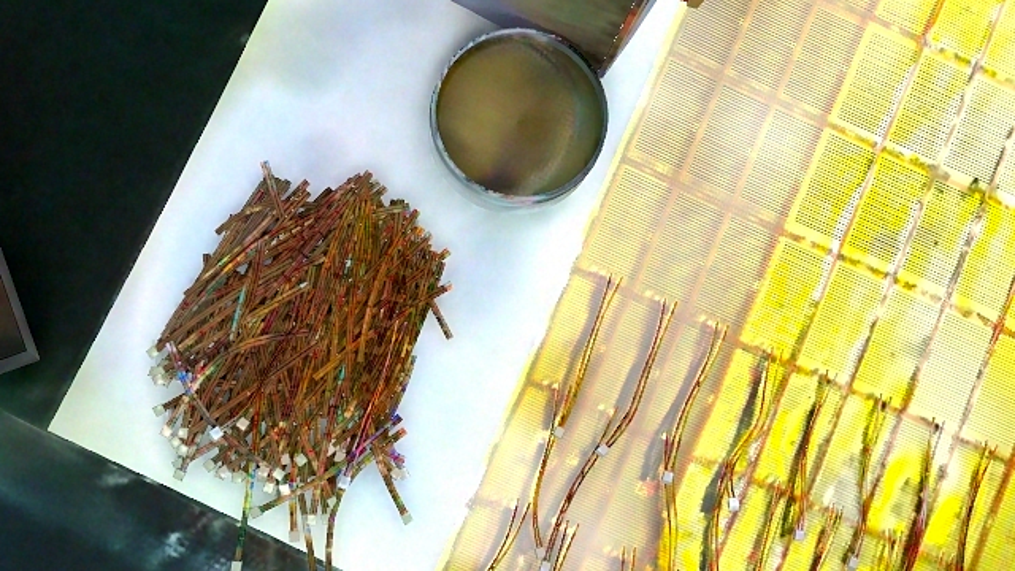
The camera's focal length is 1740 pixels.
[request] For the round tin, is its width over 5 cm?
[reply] Yes.
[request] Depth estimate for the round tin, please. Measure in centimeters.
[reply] 69.3
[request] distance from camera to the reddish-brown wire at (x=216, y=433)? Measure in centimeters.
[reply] 65.9
